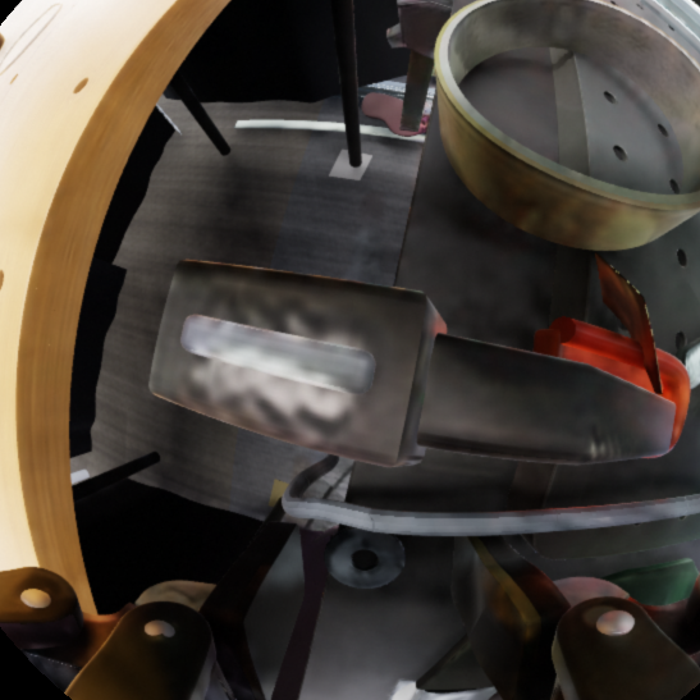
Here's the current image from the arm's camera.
Operator: I need the approach-axis distance from the fingertips to the surface at column 480, row 215.
Robot: 6 mm
Operator: How far must the end effector travel sideways and vertically to aim directly at the washer @ column 384, row 566?
Robot: Right: 2 mm, down: 9 mm
Operator: Operator question: is the surface at column 480, row 215 on the right of the gripper?
Robot: Yes
Operator: teleop check: sideways distance from claw to the surface at column 433, row 182?
Robot: Right: 15 mm
Operator: Project the fingertip-to-washer @ column 384, row 566 vector onto the approach axis: how long is it?
Robot: 10 mm
Operator: For alignment with the surface at column 552, row 577, is a rightward move of the end effector required?
Robot: Yes
Operator: What is the remaining forward travel for the fingers to reach the surface at column 552, row 577?
Robot: 14 mm
Operator: Self-check: in my camera frame, up or down to aim at the surface at column 480, row 215?
Robot: Up
